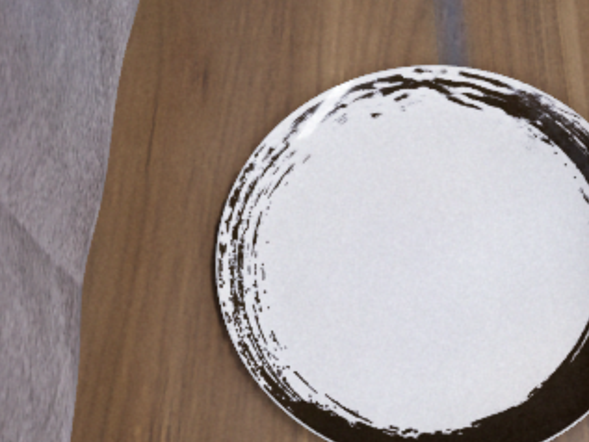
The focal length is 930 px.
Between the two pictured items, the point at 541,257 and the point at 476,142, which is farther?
the point at 476,142

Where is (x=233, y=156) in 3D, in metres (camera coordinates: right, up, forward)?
(-0.040, 0.042, 0.617)

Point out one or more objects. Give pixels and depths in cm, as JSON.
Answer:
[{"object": "white plate", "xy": [370, 327], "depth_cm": 55.0}]

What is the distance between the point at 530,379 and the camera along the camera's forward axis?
524 mm

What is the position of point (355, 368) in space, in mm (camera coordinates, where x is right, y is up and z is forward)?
(35, -85, 540)

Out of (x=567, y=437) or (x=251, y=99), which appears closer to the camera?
(x=567, y=437)

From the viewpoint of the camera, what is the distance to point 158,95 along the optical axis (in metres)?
0.646

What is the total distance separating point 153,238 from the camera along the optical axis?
1.960ft

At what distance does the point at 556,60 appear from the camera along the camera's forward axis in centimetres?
62.0

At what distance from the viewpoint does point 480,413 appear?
51.8 cm

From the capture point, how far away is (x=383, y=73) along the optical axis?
612 millimetres

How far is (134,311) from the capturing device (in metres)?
0.577

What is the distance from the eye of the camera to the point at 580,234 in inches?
21.99

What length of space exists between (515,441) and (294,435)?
0.123 meters

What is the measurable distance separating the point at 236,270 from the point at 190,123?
0.120 m

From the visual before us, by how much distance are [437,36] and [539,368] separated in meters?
0.245

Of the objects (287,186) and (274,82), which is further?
(274,82)

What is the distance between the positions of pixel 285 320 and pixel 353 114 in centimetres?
14.7
